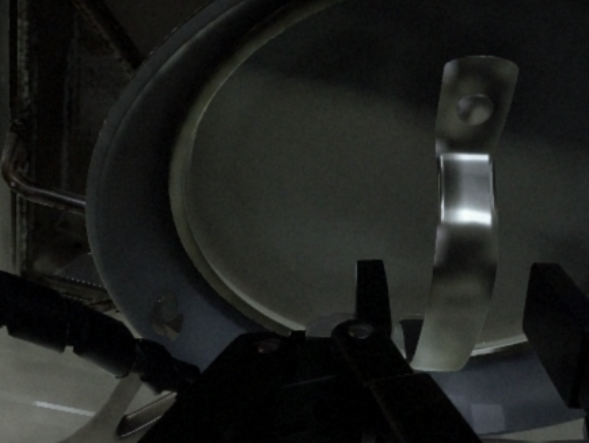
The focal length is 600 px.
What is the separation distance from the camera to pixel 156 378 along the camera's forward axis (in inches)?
5.64

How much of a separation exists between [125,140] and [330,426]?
0.284ft

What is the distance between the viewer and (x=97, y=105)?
0.26 metres

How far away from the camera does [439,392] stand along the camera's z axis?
9.3 centimetres

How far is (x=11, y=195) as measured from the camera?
275 mm

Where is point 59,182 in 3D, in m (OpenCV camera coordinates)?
(-0.112, -0.018, 0.294)

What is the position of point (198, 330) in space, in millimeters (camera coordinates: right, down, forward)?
(-36, 41, 224)

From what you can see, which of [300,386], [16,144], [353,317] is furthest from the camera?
[16,144]

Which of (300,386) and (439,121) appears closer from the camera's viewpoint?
(300,386)

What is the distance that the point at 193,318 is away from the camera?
0.729 feet

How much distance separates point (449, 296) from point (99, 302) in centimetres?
17.9

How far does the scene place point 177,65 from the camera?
0.478ft

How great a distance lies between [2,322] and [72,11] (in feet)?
0.51

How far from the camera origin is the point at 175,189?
0.593 feet

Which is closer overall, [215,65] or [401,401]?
[401,401]

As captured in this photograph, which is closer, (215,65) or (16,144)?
(215,65)

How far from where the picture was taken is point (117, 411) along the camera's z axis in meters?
0.22

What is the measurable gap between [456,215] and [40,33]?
16.2 centimetres

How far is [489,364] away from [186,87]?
6.70 inches

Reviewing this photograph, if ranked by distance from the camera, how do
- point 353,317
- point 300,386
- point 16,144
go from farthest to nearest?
point 16,144, point 353,317, point 300,386

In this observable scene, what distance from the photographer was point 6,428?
343 millimetres

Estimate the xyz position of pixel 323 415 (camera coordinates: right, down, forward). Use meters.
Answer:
(0.006, 0.040, 0.120)

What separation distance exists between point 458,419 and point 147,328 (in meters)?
0.14
